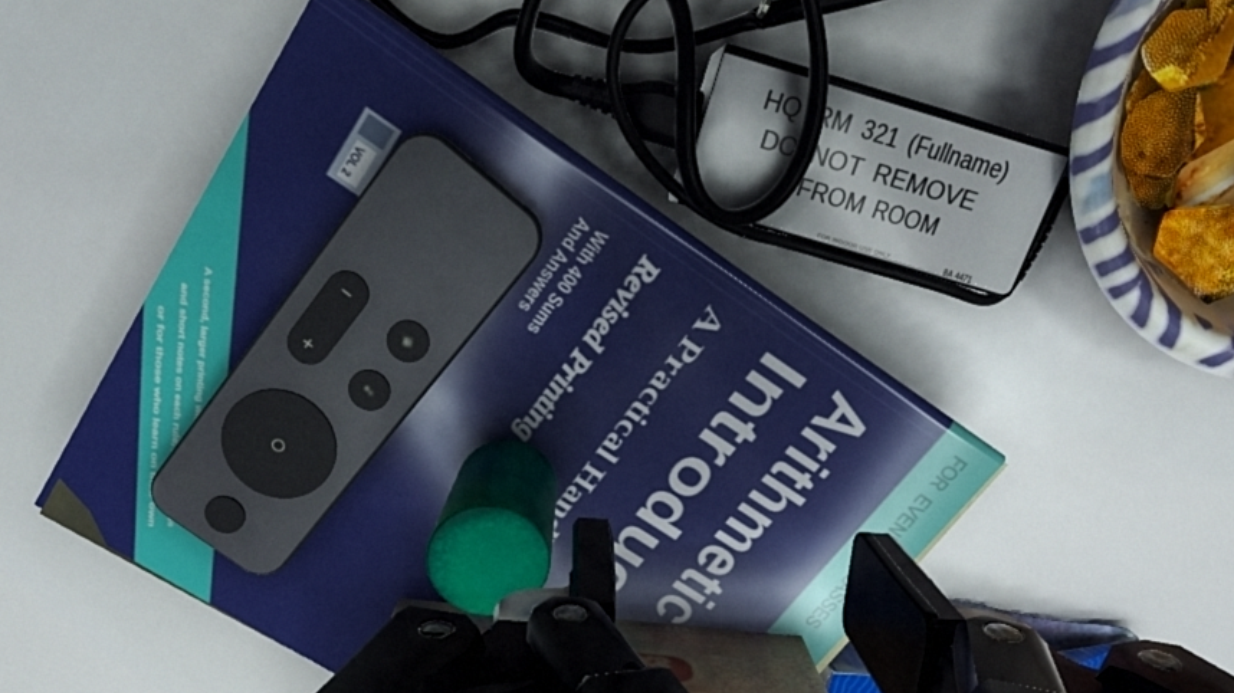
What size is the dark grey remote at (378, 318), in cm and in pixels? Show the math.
Real span ≈ 13.9 cm
Opposite edges: (208, 545), (488, 172)
Apparent span = √((488 - 208)² + (545 - 172)²) = 466 px
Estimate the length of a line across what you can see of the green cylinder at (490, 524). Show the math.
Real span ≈ 3.0 cm
Opposite edges: (444, 505), (552, 551)
Apparent span = √((552 - 444)² + (551 - 505)²) = 117 px
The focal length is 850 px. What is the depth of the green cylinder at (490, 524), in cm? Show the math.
Distance from the camera = focal length · real span / apparent span = 850 · 3.0 / 117 = 21.8 cm
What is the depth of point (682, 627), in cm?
27.3
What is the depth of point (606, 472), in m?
0.259
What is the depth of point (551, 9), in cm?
26.1
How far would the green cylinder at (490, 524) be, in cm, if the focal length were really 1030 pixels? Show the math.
Distance from the camera = focal length · real span / apparent span = 1030 · 3.0 / 117 = 26.4 cm
